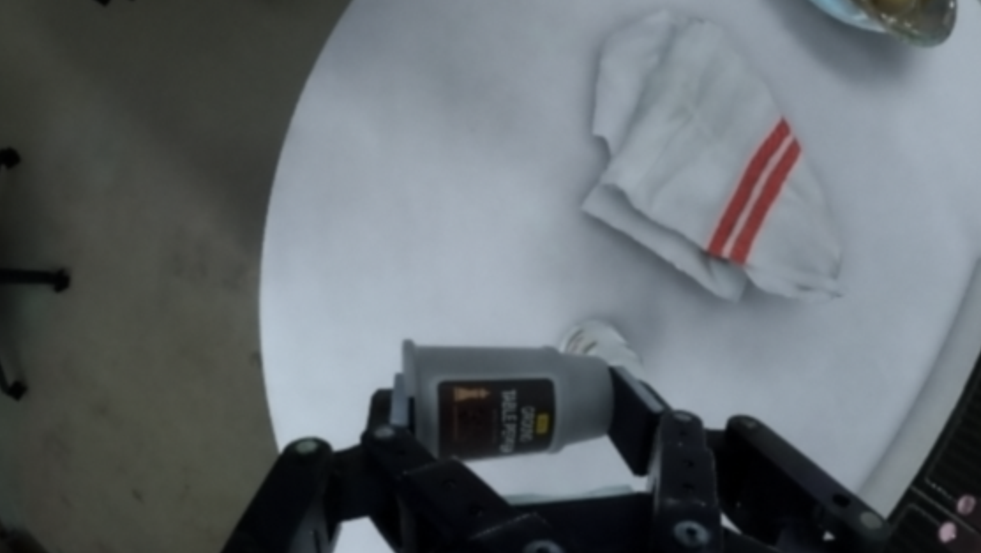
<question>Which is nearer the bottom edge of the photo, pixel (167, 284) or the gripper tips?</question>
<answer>the gripper tips</answer>
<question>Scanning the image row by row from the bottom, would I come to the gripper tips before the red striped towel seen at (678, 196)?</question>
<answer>yes</answer>
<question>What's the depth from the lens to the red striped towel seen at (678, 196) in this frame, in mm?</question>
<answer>254</answer>
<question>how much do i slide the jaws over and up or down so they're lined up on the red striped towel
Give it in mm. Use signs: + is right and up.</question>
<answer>+124, +67</answer>
